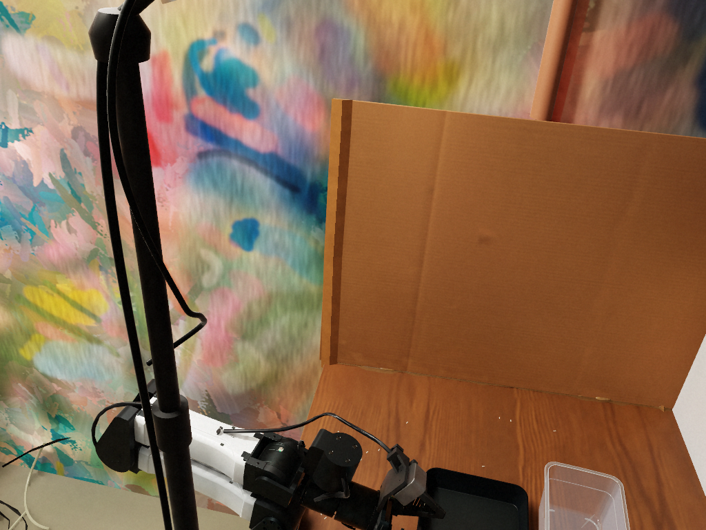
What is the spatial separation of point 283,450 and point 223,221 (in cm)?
69.1

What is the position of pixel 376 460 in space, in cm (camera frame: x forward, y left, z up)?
(123.1, -4.5, -38.0)

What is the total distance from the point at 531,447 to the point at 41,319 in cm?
130.9

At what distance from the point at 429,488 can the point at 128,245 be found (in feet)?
2.984

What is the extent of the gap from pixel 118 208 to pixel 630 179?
111.7 centimetres

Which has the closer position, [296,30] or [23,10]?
[296,30]

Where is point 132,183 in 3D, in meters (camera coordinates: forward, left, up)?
(0.420, 0.146, 0.054)

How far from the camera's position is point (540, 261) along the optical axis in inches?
50.22

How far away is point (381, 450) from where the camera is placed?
125.3cm

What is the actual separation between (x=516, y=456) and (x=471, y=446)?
8.8 centimetres

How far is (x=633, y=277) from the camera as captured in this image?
126.8 centimetres

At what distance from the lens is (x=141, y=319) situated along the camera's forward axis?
165.6cm

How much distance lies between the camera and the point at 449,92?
3.978ft

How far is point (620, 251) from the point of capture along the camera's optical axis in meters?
1.244

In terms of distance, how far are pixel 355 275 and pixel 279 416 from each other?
0.585 meters

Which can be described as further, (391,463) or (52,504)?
(52,504)

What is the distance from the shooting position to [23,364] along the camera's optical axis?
1835 mm

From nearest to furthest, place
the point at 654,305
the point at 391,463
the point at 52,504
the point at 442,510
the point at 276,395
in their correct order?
the point at 391,463
the point at 442,510
the point at 654,305
the point at 276,395
the point at 52,504

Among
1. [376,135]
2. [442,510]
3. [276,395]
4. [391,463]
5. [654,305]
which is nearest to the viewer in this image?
[391,463]

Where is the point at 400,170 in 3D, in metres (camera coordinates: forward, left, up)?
(1.217, -0.091, 0.181)

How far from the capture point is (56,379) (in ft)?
6.026

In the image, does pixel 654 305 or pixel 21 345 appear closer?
pixel 654 305

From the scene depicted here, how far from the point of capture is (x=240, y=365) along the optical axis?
1.665 metres
